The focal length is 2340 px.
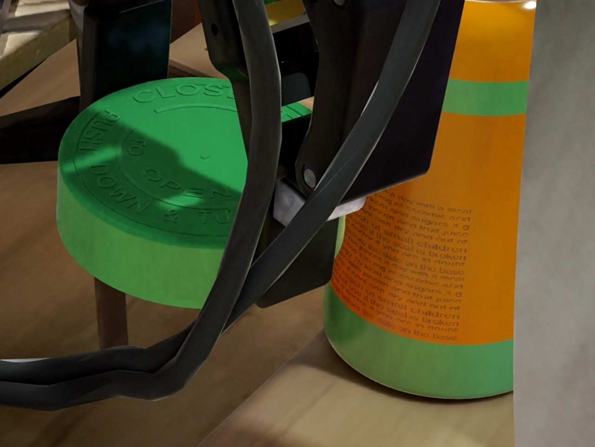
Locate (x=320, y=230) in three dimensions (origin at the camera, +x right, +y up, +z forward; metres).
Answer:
(0.005, -0.002, 0.535)

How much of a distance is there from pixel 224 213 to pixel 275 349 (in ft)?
4.997

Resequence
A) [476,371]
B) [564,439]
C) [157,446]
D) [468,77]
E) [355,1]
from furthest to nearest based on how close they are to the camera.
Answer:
[157,446], [476,371], [468,77], [564,439], [355,1]

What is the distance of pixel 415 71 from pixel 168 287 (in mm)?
94

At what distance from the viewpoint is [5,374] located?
429 millimetres

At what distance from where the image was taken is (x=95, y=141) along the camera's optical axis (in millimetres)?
560

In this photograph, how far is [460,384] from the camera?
0.806 m

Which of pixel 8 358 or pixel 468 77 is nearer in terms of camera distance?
pixel 468 77

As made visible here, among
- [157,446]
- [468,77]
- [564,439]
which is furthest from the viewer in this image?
[157,446]

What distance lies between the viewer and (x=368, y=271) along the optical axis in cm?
79.3

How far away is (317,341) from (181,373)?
17.44 inches

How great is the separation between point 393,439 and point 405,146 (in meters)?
0.318

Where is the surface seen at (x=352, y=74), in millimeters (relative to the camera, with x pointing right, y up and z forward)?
(11, 30, 468)

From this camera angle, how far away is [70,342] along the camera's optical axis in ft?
6.746

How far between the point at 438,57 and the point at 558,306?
7.1 cm

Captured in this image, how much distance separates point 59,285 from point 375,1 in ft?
5.523

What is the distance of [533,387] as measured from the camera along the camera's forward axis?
0.529 m

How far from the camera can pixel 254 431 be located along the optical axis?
79.8 centimetres

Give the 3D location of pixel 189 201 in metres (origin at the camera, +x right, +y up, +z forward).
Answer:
(-0.025, 0.005, 0.544)

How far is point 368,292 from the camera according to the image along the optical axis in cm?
79.8

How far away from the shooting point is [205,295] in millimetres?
540

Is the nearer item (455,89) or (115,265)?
(115,265)

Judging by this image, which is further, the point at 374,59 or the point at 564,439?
the point at 564,439
